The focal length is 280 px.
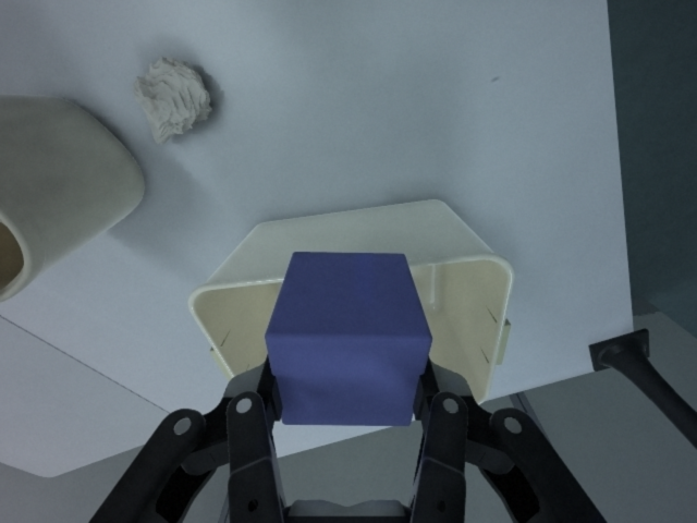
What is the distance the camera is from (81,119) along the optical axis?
0.247 m

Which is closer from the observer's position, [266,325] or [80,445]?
[266,325]

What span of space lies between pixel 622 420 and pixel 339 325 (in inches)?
54.94

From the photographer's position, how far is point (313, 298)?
113mm

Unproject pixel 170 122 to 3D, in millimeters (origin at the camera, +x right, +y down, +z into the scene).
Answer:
(-156, -121, 241)

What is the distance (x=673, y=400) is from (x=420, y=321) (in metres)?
0.474

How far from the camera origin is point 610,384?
1.060 m

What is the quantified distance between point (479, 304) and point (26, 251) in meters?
0.340

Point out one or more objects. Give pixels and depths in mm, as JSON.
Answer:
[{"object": "crumpled paper", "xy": [160, 90], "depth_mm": 225}, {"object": "purple cube", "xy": [346, 347], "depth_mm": 98}]

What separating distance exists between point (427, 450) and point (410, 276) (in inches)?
2.65

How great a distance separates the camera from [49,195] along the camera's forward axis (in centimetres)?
19.8

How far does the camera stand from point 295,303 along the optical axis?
110 millimetres

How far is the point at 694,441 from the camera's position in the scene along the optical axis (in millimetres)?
317

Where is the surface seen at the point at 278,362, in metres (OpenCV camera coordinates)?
(-0.026, 0.037, 0.102)

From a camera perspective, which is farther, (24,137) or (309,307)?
(24,137)

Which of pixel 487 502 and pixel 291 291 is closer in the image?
pixel 291 291

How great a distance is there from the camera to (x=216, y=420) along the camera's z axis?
0.096 m

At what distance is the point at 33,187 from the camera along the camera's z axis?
189mm
